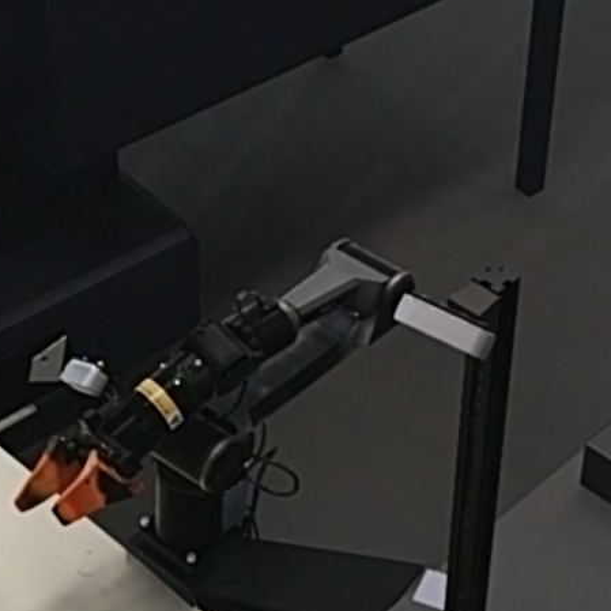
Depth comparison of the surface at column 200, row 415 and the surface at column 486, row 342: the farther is the surface at column 200, row 415.
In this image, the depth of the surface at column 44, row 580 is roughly 7.3 ft.
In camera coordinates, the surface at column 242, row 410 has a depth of 7.1 ft.
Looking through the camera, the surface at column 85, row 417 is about 6.7 ft away.
